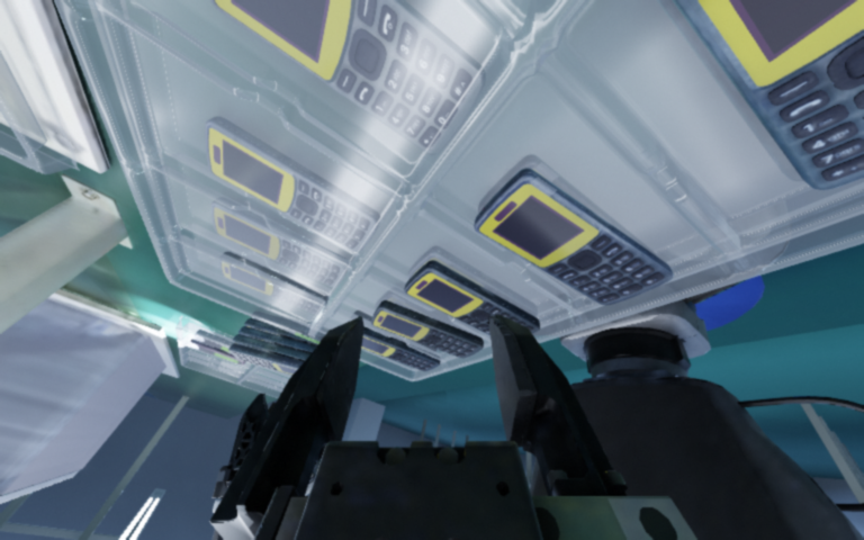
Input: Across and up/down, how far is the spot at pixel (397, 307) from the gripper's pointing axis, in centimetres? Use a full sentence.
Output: To center the spot at pixel (397, 307) on the tool axis, the gripper moves 3.3 cm left and 8.0 cm down.
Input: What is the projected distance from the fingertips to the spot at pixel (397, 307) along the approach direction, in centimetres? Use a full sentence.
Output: Projected onto the approach axis, the distance from the fingertips to the spot at pixel (397, 307) comes to 12.4 cm.
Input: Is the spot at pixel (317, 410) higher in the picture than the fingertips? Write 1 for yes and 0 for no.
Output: 0.
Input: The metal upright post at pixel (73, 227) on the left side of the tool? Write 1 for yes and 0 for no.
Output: 1
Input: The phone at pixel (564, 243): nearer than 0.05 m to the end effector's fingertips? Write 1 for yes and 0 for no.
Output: 0
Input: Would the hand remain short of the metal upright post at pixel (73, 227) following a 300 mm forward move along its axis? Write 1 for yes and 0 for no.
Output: 0
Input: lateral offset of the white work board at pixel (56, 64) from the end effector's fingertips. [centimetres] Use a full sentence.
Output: The side-to-side move that centers the gripper on the white work board at pixel (56, 64) is 21.9 cm left.
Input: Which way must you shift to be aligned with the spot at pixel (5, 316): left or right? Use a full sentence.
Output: In this image, the spot at pixel (5, 316) sits on the gripper's left.
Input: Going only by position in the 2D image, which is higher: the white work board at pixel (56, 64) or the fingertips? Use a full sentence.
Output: The white work board at pixel (56, 64) is higher in the 2D image.
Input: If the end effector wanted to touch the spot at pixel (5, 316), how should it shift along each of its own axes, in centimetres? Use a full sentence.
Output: Using the gripper's own axes, the move from the fingertips to the spot at pixel (5, 316) is 36.9 cm left, 6.3 cm down and 8.6 cm forward.
